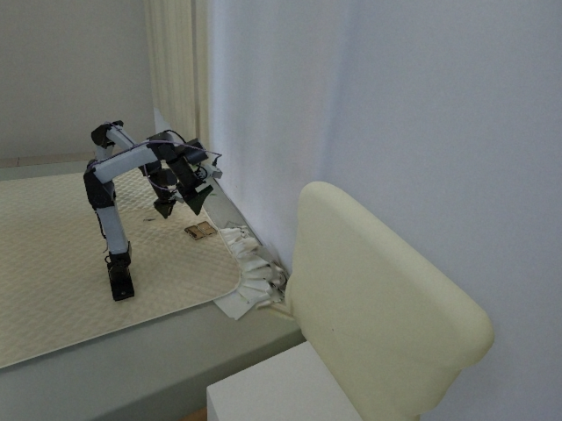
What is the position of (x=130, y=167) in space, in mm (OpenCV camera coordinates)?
(-455, -131, 995)

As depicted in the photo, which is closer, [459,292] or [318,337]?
[459,292]

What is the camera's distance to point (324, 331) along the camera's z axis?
1.02 meters

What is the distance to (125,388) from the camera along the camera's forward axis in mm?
947

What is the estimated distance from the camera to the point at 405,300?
2.342 feet

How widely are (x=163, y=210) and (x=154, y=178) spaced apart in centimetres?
15.9

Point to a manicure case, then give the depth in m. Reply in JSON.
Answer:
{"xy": [208, 230], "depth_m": 1.569}

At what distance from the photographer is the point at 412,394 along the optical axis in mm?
753

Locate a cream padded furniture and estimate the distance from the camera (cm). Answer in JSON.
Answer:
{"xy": [372, 285], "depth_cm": 79.5}

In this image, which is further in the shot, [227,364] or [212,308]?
[212,308]

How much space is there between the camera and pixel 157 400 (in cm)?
97.2

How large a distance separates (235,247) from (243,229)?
168 mm

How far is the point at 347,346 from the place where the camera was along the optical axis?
92.3cm

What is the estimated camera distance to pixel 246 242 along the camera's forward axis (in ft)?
4.84

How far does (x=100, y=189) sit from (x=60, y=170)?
1309 millimetres

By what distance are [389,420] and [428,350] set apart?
11.81 inches

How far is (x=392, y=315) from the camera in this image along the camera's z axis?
751 mm

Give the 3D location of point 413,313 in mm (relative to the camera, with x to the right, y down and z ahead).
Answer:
(289, 226, 699)

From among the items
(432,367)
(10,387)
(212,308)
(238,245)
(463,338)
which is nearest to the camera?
(463,338)
